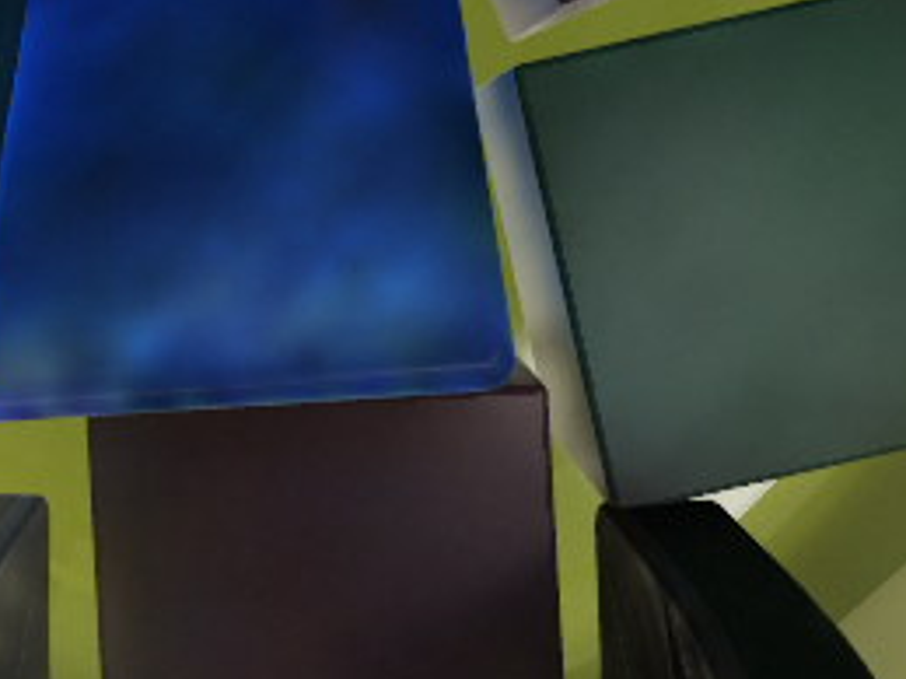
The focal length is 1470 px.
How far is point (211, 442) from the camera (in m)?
0.079
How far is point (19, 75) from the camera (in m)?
0.090
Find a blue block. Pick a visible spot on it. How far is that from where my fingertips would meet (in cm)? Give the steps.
Where the fingertips would meet: pixel (326, 671), depth ≈ 8.4 cm
Blue block: pixel (306, 117), depth ≈ 8.6 cm
Forward = object depth − fingertip depth = 8.6 − 8.4 = 0.2 cm
Right of the fingertips ≈ -0.1 cm
Down from the fingertips ≈ -3.2 cm
Straight-line distance = √(forward² + right² + down²) = √(0.2² + (-0.1)² + (-3.2)²) = 3.2 cm
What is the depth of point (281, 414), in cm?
7.9
